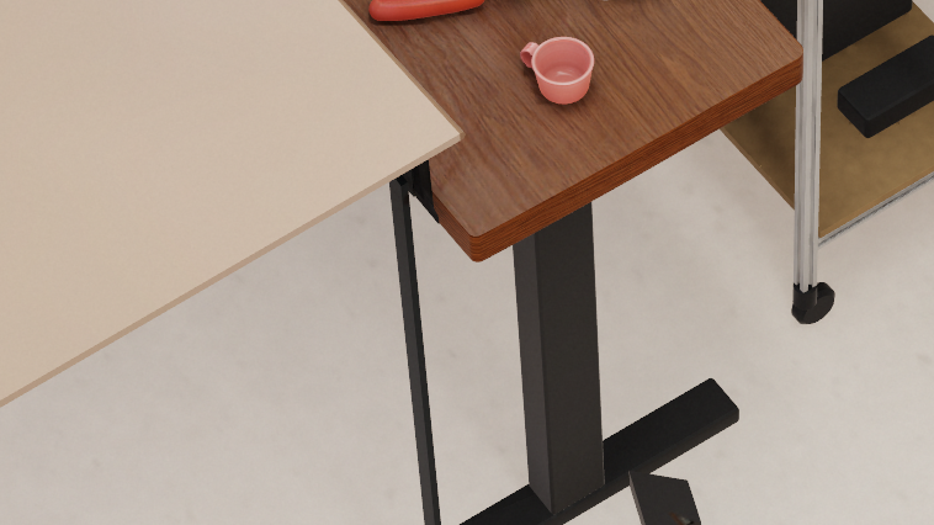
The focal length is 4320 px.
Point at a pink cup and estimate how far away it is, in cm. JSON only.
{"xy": [572, 59], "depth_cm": 422.5}
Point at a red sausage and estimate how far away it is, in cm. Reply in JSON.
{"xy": [415, 6], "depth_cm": 426.7}
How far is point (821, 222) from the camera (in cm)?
479.2
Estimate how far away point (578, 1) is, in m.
4.295
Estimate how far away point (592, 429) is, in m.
4.650
